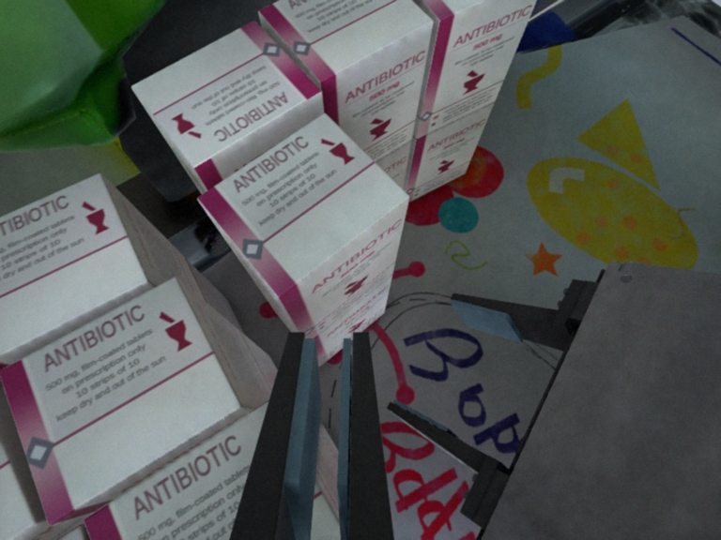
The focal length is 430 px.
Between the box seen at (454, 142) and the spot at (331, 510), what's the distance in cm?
27.9
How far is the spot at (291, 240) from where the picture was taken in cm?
17.2
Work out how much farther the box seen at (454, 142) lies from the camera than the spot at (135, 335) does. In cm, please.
17.8
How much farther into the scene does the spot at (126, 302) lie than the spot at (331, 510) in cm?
3.1
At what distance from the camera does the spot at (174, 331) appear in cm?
15.9
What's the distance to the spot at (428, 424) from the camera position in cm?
22.2
